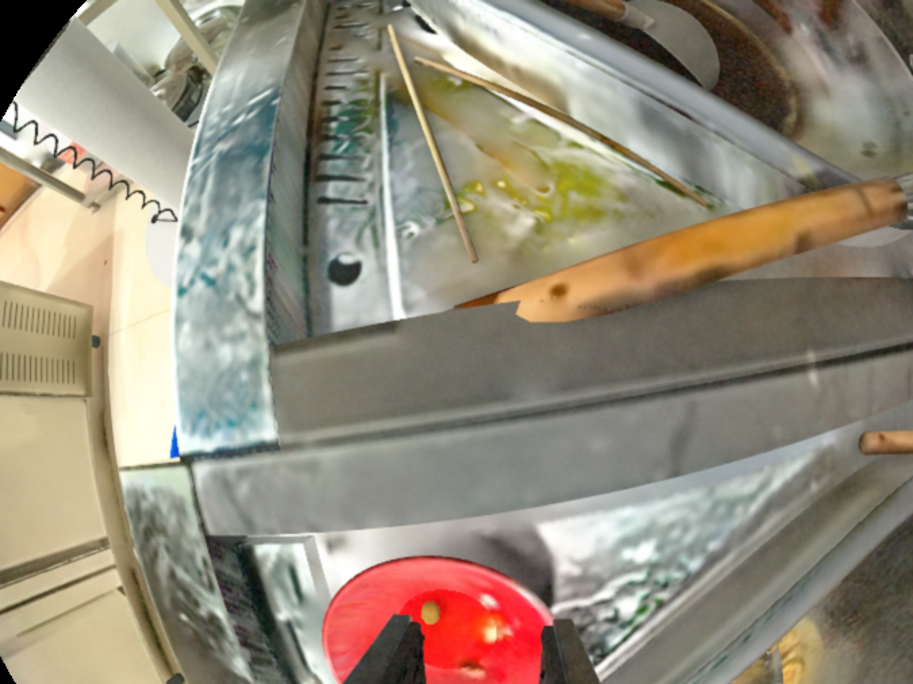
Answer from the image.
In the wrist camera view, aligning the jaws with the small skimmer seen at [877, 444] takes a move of twelve inches to the right and one inch up.
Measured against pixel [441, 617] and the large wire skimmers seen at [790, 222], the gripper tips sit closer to pixel [441, 617].
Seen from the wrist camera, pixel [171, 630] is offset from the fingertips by nine inches to the left.
